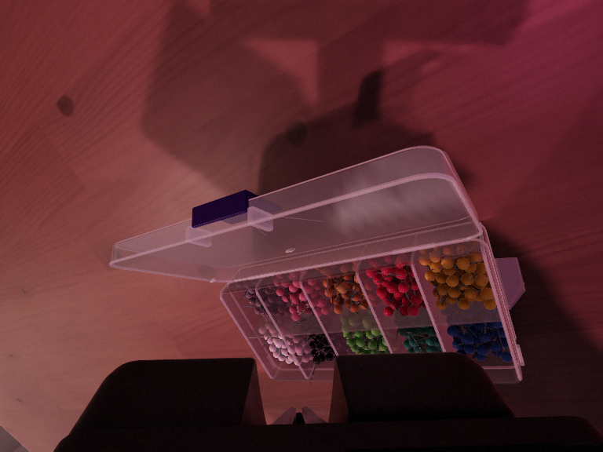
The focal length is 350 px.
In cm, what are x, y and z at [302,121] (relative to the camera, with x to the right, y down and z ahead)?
(0.0, -4.1, 13.8)

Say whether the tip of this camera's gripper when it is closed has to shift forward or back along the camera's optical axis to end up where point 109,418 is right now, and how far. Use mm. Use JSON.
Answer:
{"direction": "back", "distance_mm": 107}

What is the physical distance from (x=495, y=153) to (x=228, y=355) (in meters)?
0.202

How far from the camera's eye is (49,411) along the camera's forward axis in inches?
17.79

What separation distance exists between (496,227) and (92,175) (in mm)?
204

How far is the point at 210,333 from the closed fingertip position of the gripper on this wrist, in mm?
106

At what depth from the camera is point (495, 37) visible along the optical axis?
10.4 cm

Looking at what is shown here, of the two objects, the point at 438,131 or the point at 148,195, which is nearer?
the point at 438,131

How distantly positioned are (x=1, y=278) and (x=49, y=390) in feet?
0.603

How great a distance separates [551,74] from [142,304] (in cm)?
25.4

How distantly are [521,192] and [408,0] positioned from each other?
7.4cm

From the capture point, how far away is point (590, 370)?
14.7 centimetres

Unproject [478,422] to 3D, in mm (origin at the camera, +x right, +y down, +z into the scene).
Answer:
(19, 21, 37)

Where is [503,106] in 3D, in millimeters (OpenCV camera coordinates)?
(64, -38, 112)

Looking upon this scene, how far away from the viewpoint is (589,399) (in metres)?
0.154

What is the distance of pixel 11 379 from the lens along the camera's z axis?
44.2 centimetres

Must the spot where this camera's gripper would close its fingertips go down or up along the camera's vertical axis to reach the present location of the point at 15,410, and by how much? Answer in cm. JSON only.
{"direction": "down", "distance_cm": 18.8}

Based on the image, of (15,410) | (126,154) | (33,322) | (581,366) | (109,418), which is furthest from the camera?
(15,410)

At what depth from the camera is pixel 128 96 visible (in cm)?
16.2

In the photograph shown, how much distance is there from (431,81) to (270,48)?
2.30 inches

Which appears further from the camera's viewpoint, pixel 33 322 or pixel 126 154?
pixel 33 322

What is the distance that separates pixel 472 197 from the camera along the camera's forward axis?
5.09 inches

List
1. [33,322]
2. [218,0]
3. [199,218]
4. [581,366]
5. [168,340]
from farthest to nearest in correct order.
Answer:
[33,322] > [168,340] > [581,366] > [218,0] > [199,218]

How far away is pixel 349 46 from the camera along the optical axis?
119 millimetres

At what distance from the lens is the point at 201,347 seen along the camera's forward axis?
0.246 metres

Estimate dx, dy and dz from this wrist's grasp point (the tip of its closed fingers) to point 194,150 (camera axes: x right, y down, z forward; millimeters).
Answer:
(-49, -115, 17)
